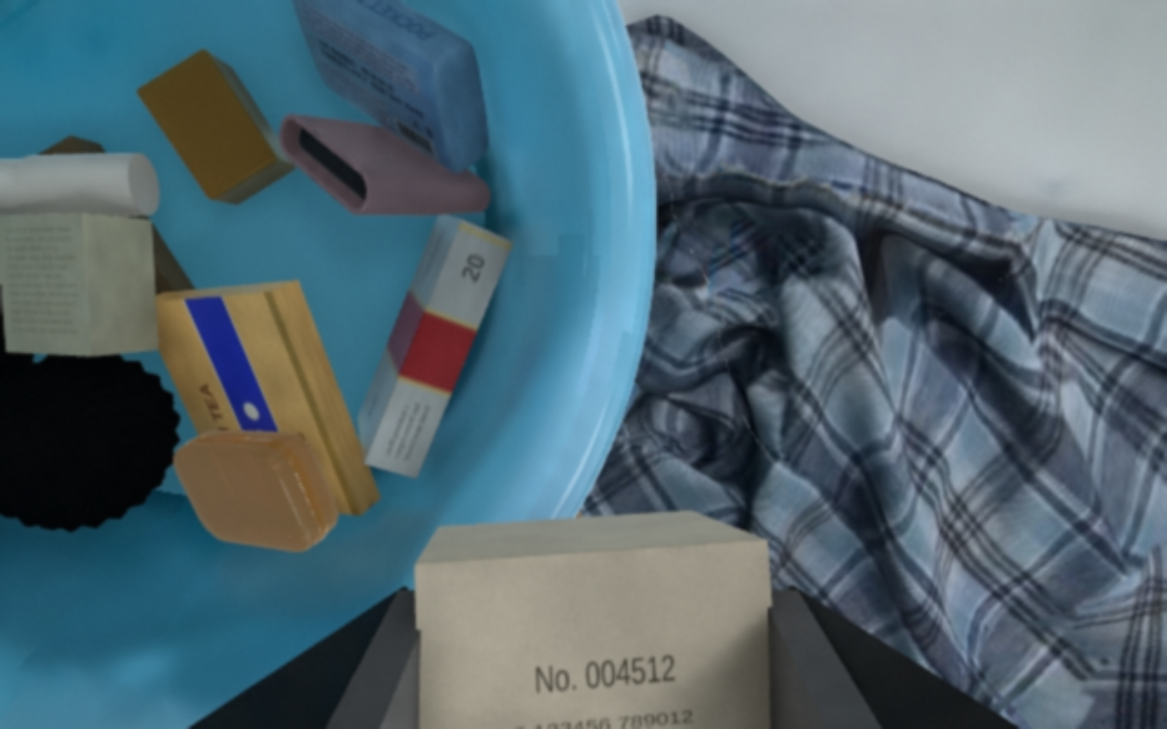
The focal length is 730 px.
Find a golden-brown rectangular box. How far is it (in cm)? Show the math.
Location: (241, 168)
Edge pixels: (177, 154), (255, 103)
Size in the image = sqrt((255 - 177)^2 + (154 - 103)^2) = 93 px
Physical size ≈ 3.6 cm
Distance from the camera = focal length * physical size / size in the image = 730 * 3.6 / 93 = 28.3 cm
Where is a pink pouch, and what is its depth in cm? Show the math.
Location: (394, 172)
Edge pixels: (288, 159), (486, 184)
Size in the image = sqrt((486 - 288)^2 + (184 - 159)^2) = 200 px
Physical size ≈ 6.8 cm
Distance from the camera = focal length * physical size / size in the image = 730 * 6.8 / 200 = 24.8 cm
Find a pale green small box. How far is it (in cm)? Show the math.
Location: (77, 288)
Edge pixels: (75, 213), (81, 355)
Size in the image = sqrt((81 - 75)^2 + (355 - 213)^2) = 142 px
Physical size ≈ 4.6 cm
Distance from the camera = focal length * physical size / size in the image = 730 * 4.6 / 142 = 23.6 cm
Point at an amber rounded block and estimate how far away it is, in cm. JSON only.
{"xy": [241, 505], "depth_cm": 25.8}
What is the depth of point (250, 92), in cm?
28.8
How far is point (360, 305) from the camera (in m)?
0.302
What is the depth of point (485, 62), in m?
0.235
